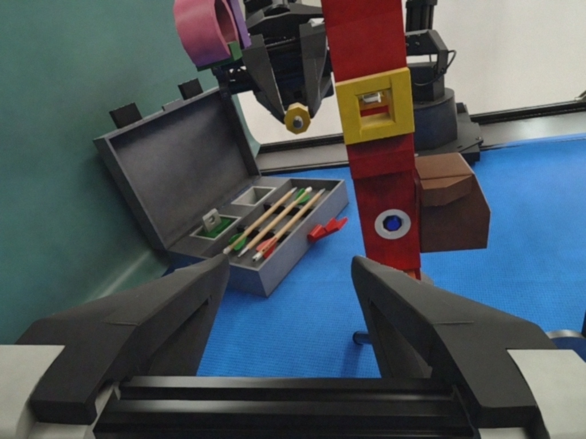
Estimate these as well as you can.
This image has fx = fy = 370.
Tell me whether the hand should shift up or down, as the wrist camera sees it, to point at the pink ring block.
up
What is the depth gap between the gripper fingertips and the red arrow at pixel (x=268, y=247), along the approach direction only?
0.277 metres
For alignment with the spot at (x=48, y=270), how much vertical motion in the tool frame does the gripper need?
0.167 metres down
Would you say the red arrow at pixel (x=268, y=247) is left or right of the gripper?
left
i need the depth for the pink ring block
0.170 metres
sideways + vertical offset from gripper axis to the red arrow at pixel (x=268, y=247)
0.035 metres left and 0.170 metres down
